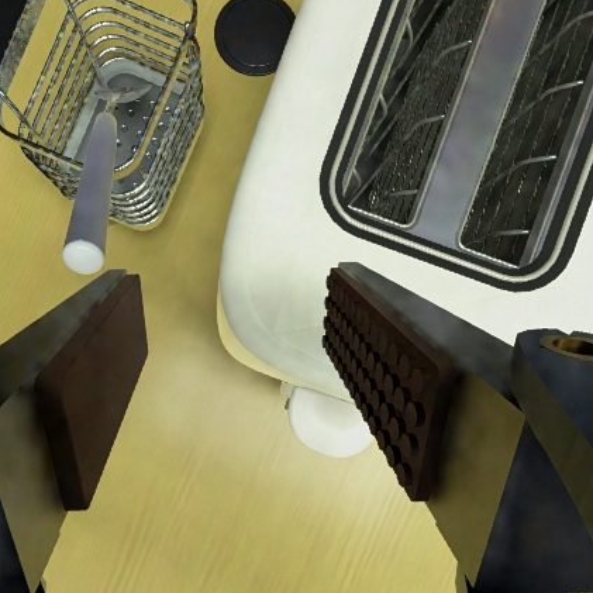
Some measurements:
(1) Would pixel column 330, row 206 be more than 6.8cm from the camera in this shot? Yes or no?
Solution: Yes.
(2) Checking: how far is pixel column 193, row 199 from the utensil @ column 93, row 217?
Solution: Roughly 16cm.
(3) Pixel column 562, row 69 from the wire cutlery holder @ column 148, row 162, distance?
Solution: Roughly 22cm.
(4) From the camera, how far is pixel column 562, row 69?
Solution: Roughly 20cm.
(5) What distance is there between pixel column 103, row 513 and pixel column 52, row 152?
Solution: Roughly 23cm.
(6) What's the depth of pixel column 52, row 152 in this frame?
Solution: Roughly 19cm.
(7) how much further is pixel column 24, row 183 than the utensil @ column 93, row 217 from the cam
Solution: Roughly 14cm.
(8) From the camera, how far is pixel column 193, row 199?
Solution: Roughly 31cm.
